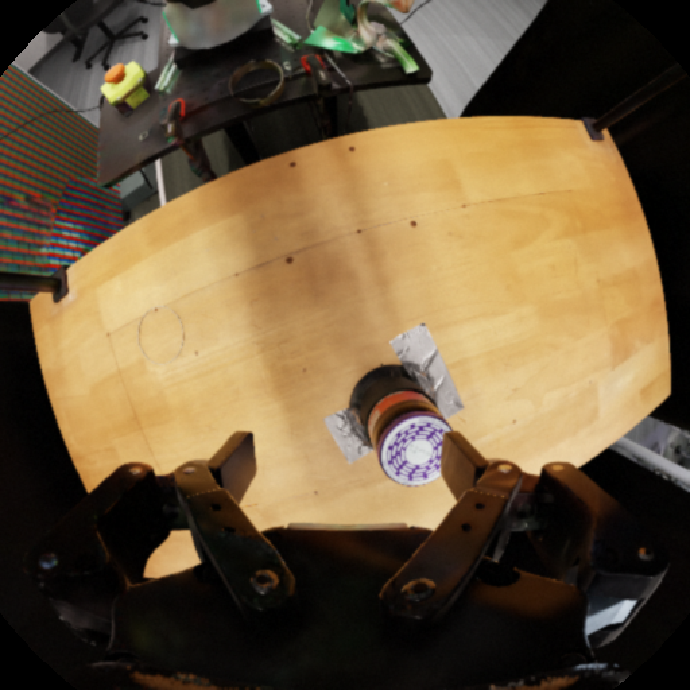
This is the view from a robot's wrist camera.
1. Please estimate how far the short silver tape located at (357, 445) lies from the black jar holder located at (382, 384). Measure in centimetres.
9.5 centimeters
2. The black jar holder located at (382, 384) is how far from the camera in centimetres?
32.9 centimeters
3. Work out how far pixel (477, 334) is from the camera's viewpoint. Measure in centimetres.
35.8 centimeters
4. For the log: distance between pixel (423, 384) and the stop button located at (127, 99) in centimetres?
67.8 centimeters
5. Camera-to-pixel (600, 182) range in centimetres?
34.0 centimeters
6. Camera-to-stop button located at (127, 99) range in centimetres?
30.0 centimeters
